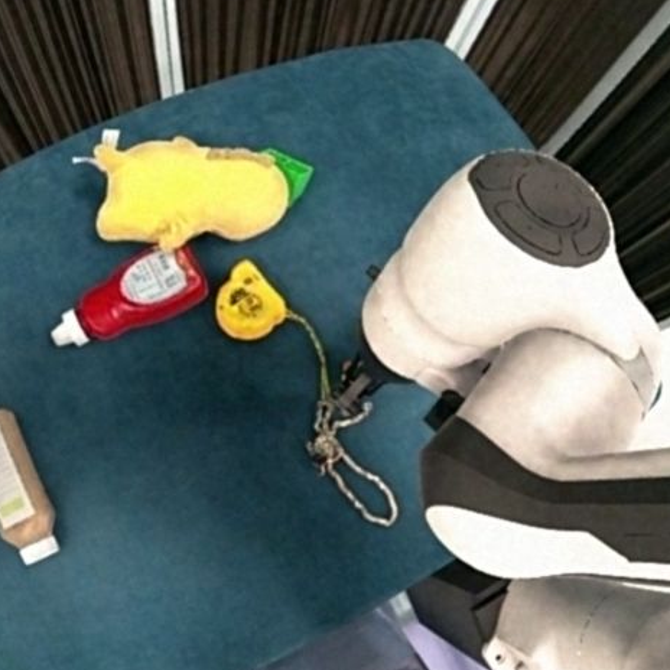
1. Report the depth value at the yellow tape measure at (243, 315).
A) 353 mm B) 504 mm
B)
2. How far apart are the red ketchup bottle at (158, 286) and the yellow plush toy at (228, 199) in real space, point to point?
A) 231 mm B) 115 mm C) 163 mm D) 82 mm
B)
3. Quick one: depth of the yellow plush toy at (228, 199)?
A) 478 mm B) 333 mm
A)
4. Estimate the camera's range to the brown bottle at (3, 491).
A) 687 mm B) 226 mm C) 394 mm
C)
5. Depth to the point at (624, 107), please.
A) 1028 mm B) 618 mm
A)
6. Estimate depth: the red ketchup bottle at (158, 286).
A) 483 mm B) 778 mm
A)
